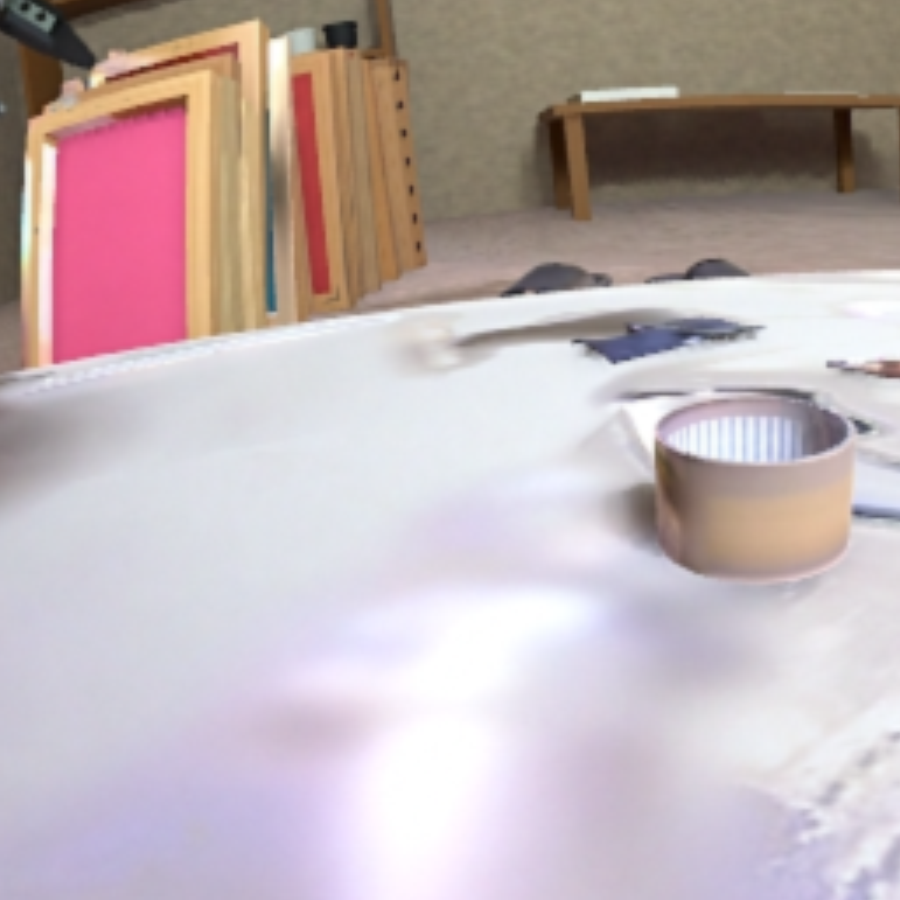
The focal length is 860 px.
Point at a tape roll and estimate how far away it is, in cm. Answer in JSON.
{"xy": [737, 488], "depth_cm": 30.4}
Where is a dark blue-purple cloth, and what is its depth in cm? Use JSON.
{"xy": [653, 337], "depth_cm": 65.5}
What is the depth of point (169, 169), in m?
1.060
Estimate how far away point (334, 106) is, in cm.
133.5
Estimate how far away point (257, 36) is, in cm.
114.2
